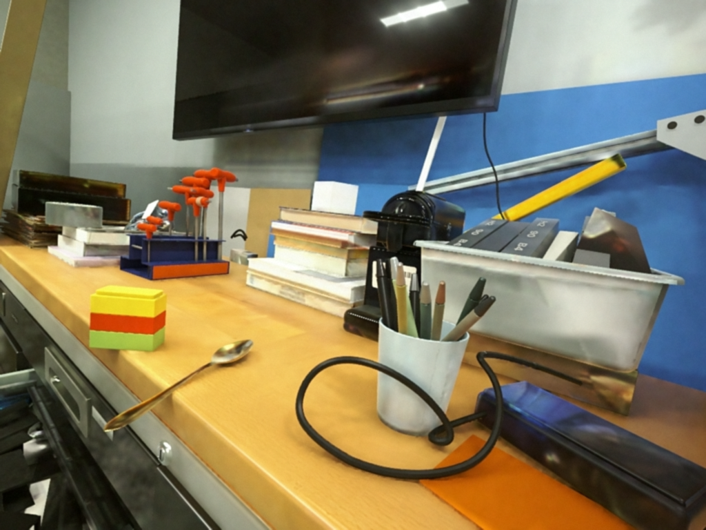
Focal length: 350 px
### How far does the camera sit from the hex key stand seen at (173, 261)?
75.3 cm

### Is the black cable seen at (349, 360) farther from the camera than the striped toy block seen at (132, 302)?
no

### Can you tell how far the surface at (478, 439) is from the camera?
28.7 cm

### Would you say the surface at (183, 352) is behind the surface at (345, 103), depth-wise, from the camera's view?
no

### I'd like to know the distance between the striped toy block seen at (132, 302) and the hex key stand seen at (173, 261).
41.7 cm

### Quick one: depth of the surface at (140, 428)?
34.6 cm

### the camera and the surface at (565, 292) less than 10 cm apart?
no

